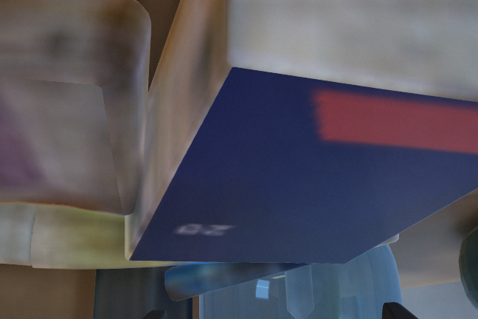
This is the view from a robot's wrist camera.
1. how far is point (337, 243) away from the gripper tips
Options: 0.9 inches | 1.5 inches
1.5 inches
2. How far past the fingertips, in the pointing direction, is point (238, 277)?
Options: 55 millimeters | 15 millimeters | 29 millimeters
55 millimeters
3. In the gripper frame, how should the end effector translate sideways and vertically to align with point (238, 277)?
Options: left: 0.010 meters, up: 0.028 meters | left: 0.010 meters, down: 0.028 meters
left: 0.010 meters, down: 0.028 meters
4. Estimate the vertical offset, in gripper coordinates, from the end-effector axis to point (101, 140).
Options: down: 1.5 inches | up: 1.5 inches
up: 1.5 inches
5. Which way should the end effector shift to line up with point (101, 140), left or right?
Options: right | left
left
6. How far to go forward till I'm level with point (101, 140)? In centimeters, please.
1.0 centimeters.
